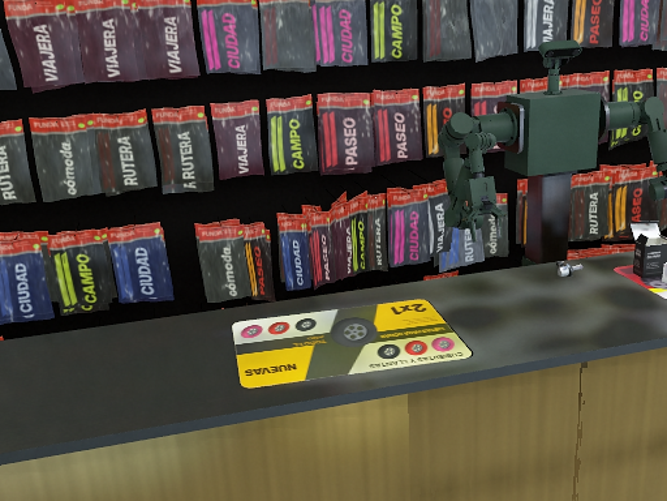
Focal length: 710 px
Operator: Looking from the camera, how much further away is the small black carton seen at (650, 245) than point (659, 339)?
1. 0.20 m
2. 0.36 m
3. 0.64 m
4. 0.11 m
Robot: 2
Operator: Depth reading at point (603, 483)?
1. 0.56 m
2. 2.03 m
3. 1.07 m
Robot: 2
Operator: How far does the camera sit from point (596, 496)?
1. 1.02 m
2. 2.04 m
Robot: 2
